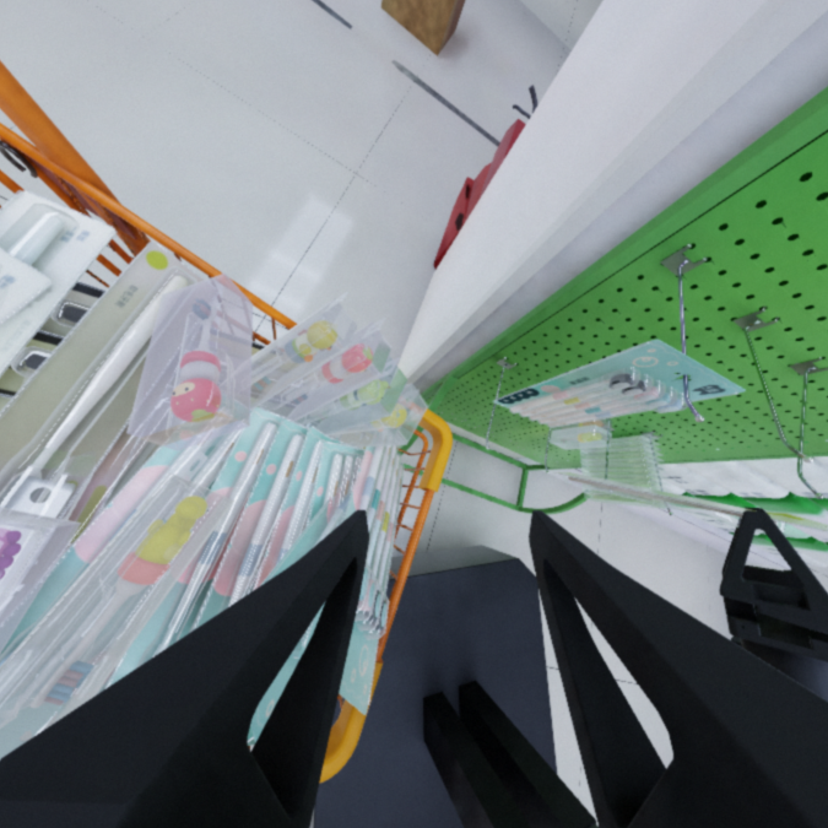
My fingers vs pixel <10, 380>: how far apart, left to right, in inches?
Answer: left: 12.6 inches
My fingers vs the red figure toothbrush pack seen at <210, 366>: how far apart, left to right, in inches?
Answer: left: 5.7 inches
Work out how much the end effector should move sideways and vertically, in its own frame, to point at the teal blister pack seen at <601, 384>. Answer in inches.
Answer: right: 6.3 inches / down: 0.8 inches
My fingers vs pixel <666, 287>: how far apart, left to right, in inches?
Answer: right: 10.0 inches
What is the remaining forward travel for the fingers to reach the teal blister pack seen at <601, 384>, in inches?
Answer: 8.2 inches
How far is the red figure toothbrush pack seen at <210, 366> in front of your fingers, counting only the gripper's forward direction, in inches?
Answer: 3.6 inches
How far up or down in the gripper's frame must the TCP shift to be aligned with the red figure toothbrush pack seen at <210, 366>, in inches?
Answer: up: 1.2 inches
